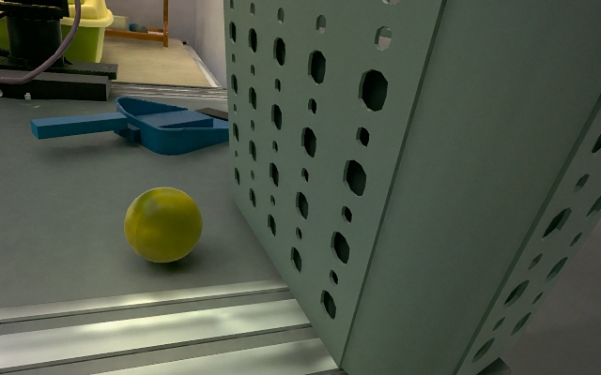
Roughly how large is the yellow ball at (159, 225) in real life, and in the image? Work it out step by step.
Physical span ≈ 4.2 cm
Opposite edges: (123, 225), (202, 225)
Apparent span = 202 − 123 = 79 px
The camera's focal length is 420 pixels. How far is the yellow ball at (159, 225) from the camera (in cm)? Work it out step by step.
Distance = focal length × physical span / apparent span = 420 × 4.2 / 79 = 22.3 cm
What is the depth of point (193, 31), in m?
1.359
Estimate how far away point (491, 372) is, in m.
0.199
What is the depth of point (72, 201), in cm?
29.9
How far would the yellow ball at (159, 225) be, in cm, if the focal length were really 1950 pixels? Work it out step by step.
Distance = focal length × physical span / apparent span = 1950 × 4.2 / 79 = 103.7 cm
